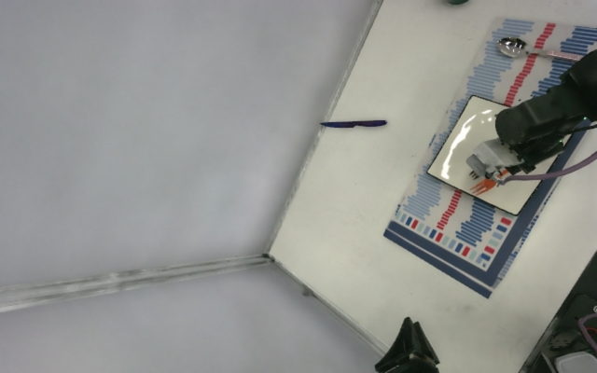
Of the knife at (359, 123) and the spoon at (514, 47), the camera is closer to the spoon.
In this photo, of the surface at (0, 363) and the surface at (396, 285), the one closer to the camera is the surface at (0, 363).
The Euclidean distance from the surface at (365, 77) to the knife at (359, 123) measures 6 in.
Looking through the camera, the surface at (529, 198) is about 25 in away.
